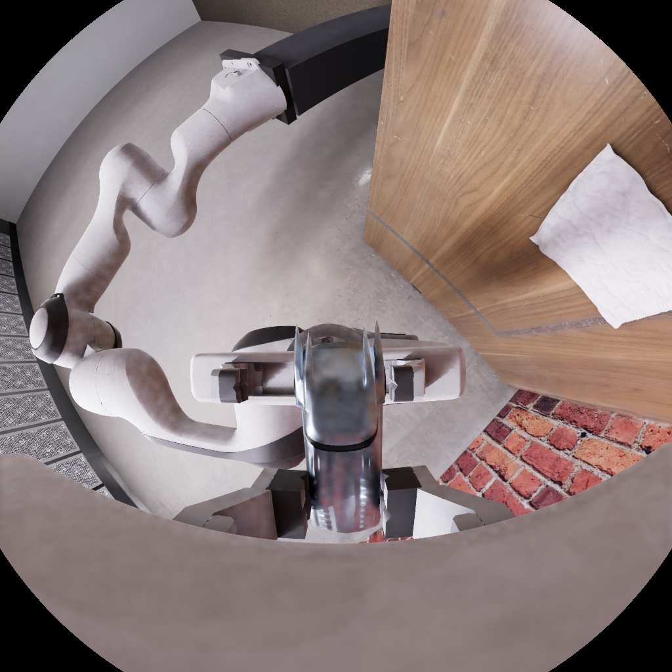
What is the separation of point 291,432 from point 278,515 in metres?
0.252

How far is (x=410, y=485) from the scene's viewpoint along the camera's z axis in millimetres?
65

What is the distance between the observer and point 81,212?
980 mm

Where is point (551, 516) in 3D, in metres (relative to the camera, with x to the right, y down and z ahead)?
(0.035, 0.030, 0.028)

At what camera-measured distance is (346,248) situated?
0.898m

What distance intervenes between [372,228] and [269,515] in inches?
31.15

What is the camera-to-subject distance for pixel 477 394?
0.869 meters

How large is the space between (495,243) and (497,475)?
57.9cm

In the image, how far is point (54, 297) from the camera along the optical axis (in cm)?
28.8

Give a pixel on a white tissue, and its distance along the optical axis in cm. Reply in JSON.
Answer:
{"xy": [629, 274], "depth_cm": 18.5}

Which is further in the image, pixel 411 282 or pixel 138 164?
pixel 411 282

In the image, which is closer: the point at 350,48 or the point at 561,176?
the point at 561,176

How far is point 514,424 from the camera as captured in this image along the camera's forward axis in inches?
26.19

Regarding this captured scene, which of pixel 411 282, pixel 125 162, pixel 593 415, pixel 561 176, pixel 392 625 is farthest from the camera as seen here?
pixel 411 282

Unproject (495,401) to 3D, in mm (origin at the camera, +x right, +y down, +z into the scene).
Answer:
(581, 241, 865)

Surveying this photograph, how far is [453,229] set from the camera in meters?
0.460

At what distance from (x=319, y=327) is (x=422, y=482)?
0.195 meters

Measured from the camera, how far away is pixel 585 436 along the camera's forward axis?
0.404 meters
